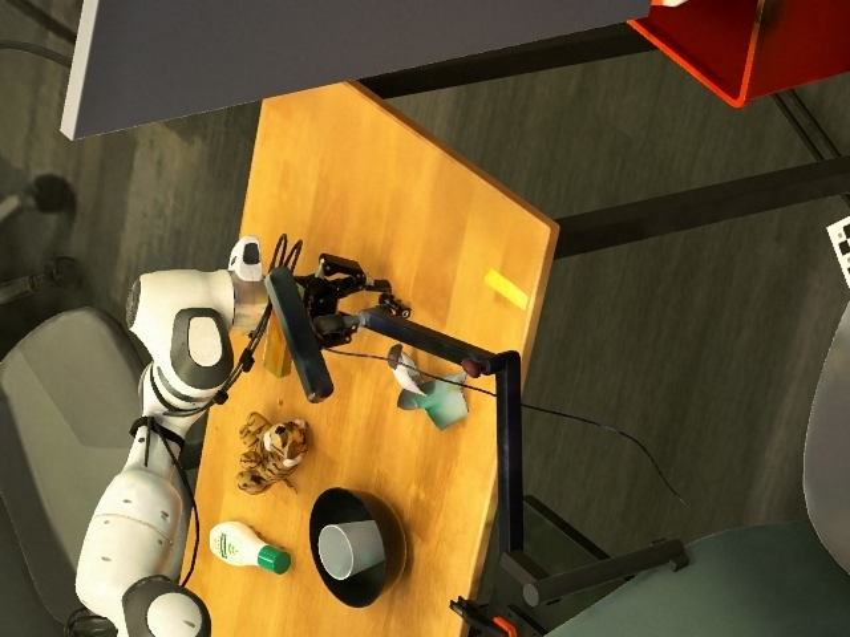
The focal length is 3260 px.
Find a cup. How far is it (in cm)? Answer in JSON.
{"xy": [339, 542], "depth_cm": 454.5}
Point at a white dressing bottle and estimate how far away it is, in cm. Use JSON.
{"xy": [231, 535], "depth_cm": 478.0}
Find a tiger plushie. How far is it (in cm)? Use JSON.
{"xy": [283, 445], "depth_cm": 461.8}
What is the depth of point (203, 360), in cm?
425.5
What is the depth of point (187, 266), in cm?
613.2
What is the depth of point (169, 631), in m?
4.03
